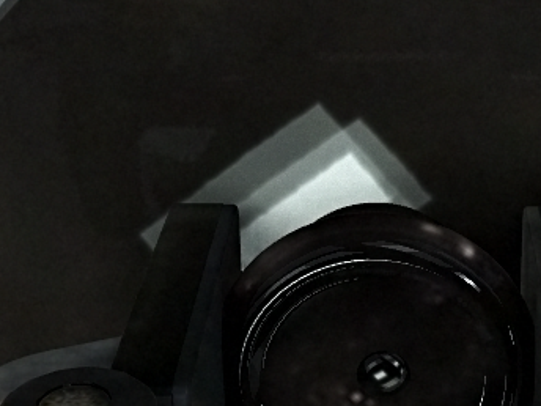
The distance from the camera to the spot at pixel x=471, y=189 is 143 mm.
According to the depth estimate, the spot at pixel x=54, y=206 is 148 mm from the camera.
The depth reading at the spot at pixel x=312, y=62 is 139 mm.
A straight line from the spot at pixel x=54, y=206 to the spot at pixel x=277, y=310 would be 31 mm long.
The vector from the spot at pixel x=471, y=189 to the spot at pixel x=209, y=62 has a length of 29 mm.
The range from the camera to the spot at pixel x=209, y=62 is 140 mm.
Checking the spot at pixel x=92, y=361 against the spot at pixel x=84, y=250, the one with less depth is the spot at pixel x=92, y=361.
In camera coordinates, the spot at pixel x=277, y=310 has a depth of 129 mm.
